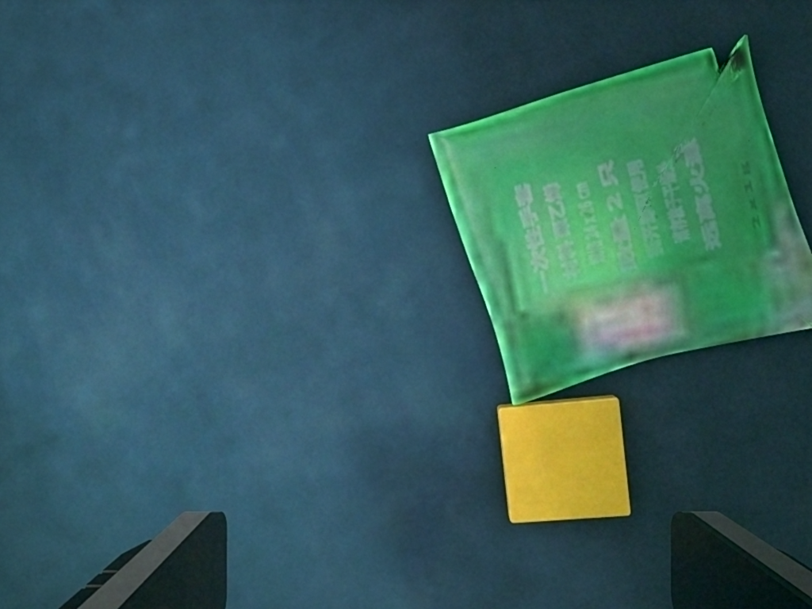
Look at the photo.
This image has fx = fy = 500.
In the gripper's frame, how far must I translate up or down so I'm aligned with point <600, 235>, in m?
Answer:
up 0.070m
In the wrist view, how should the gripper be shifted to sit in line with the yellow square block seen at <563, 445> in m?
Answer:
right 0.039m, up 0.007m
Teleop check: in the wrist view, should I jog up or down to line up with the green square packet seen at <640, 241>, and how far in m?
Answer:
up 0.068m
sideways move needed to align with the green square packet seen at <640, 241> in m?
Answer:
right 0.060m
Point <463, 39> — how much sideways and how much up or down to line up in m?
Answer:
right 0.009m, up 0.131m
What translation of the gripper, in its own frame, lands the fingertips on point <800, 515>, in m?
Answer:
right 0.109m, down 0.013m, forward 0.046m
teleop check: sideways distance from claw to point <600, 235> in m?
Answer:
right 0.048m
